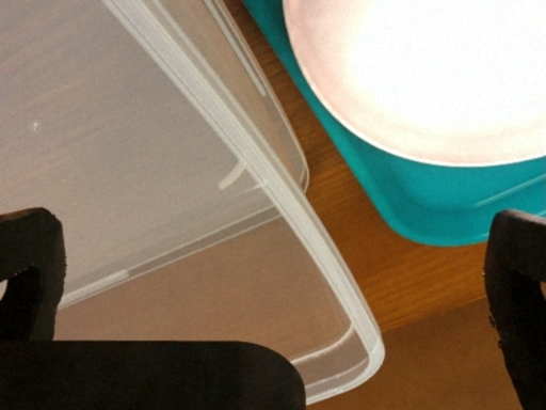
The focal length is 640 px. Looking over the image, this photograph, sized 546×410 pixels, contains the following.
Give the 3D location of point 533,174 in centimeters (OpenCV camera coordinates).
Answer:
(12.9, -1.5, 31.9)

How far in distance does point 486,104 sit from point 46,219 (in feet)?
0.69

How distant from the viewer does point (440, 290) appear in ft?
1.28

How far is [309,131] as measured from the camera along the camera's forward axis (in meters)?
0.29

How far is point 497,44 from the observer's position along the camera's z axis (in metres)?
0.26

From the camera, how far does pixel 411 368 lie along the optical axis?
0.39m

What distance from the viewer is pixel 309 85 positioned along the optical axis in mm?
235

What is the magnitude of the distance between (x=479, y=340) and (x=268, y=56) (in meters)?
0.23

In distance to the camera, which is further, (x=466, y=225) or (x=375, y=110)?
(x=466, y=225)

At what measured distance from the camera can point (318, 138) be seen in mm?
290

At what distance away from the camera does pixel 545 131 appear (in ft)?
0.92

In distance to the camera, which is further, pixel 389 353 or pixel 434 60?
pixel 389 353

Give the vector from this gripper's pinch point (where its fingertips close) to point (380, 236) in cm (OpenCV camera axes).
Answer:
(5.7, 1.0, 21.1)

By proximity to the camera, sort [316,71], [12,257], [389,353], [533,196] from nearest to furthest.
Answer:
[12,257], [316,71], [533,196], [389,353]

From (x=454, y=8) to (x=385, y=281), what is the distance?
7.00 inches

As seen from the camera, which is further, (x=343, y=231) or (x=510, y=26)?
(x=343, y=231)

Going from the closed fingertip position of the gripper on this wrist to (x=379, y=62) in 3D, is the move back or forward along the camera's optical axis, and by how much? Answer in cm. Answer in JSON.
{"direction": "forward", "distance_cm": 12.1}

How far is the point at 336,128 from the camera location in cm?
26.2

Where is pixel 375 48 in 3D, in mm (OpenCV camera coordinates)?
(40, -61, 250)

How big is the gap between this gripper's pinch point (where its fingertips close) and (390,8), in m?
0.14

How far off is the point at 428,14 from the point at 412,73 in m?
0.03

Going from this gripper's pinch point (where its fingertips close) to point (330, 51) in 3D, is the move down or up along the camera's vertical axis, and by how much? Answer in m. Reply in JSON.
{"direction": "up", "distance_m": 0.065}

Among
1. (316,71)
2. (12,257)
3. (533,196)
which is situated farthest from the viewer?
(533,196)

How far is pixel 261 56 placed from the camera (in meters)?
0.26

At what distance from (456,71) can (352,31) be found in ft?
0.17

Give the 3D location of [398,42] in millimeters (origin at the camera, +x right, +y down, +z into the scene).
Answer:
(49, -63, 250)

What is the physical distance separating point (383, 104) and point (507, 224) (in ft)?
0.50
